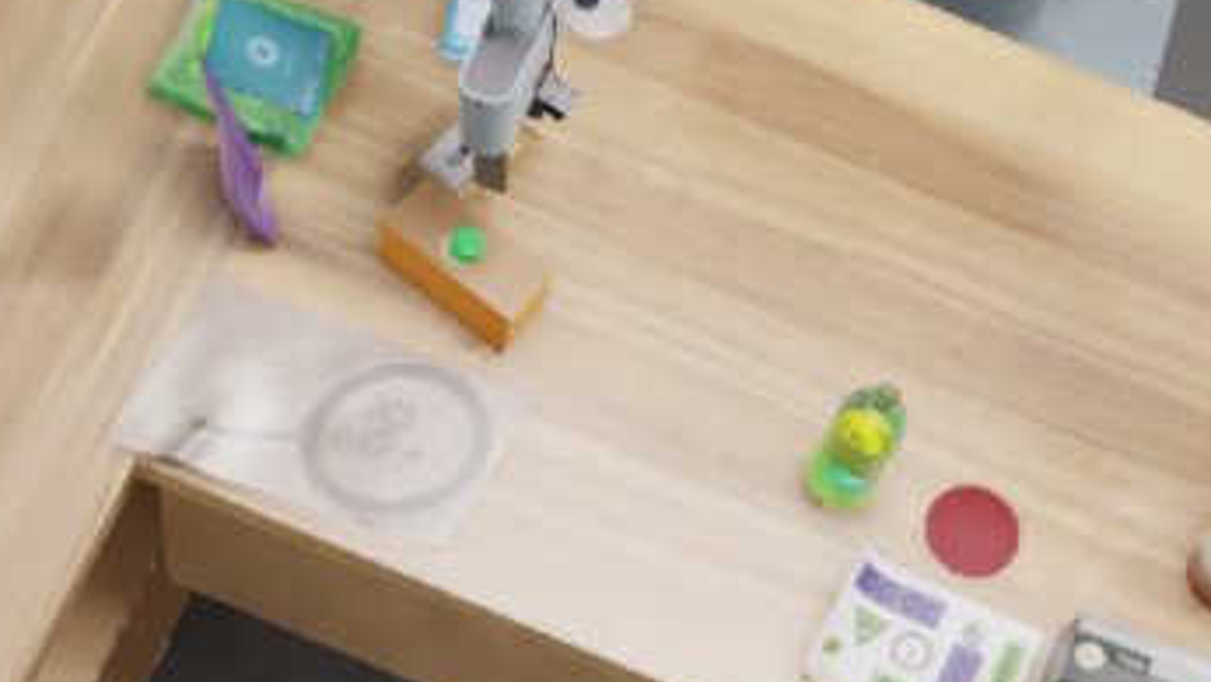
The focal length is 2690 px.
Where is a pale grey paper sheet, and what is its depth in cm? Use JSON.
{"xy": [337, 382], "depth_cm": 242.8}
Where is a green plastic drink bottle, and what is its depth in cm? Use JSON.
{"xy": [855, 449], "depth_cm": 231.5}
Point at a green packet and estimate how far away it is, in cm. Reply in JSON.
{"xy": [183, 61], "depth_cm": 247.7}
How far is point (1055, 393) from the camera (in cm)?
250.8
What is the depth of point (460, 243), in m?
2.383
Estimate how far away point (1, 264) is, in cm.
242.9
